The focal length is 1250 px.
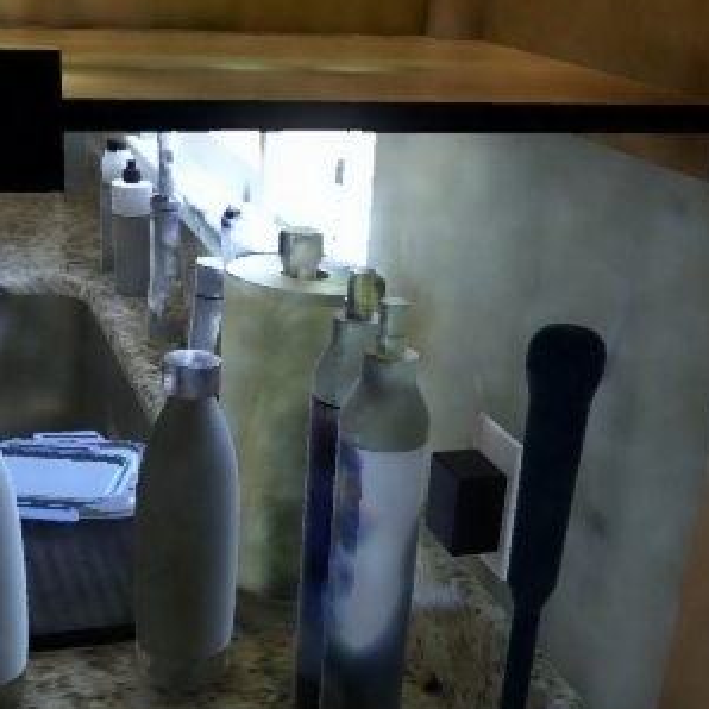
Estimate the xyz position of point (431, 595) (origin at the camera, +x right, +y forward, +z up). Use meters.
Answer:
(0.065, 1.032, -0.201)

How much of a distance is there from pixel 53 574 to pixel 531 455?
55.1 cm

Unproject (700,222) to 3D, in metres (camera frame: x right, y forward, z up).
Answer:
(0.189, 0.710, 0.071)

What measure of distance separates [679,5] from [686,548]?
29.6 centimetres

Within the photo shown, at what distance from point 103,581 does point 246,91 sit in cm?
64.8

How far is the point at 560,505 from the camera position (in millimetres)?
774

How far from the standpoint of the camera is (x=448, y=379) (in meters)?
1.037

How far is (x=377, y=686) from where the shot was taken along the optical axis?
2.874 feet

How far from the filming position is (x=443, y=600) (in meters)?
1.009

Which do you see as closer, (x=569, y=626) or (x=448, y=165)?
(x=569, y=626)

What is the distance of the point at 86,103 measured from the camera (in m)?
0.548

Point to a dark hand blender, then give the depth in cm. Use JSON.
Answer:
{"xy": [550, 462], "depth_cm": 76.3}

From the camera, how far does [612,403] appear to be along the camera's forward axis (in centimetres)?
79.9

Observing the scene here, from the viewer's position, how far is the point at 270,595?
1.115 metres

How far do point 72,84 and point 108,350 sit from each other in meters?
1.351

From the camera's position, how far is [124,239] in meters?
2.010

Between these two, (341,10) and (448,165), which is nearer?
(341,10)

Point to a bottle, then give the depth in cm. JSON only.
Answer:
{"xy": [172, 650], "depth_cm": 98.3}
